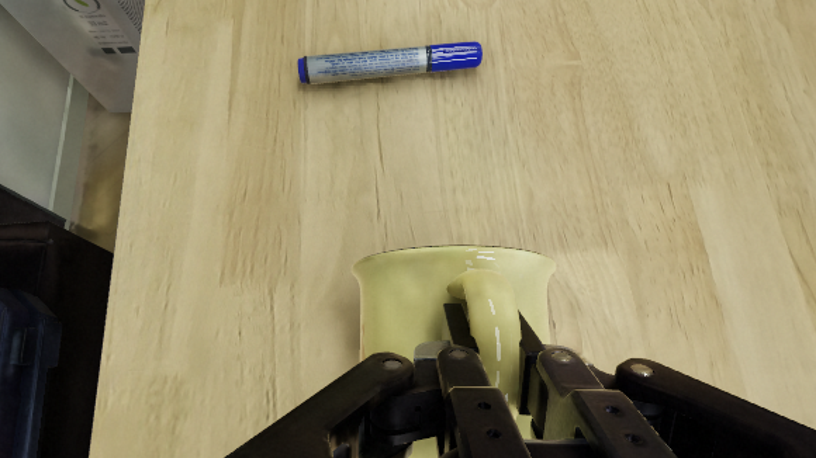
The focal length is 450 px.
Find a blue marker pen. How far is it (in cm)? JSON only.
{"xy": [373, 68], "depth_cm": 31.1}
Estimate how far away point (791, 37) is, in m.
0.328
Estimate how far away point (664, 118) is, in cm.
31.1
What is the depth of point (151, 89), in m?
0.329
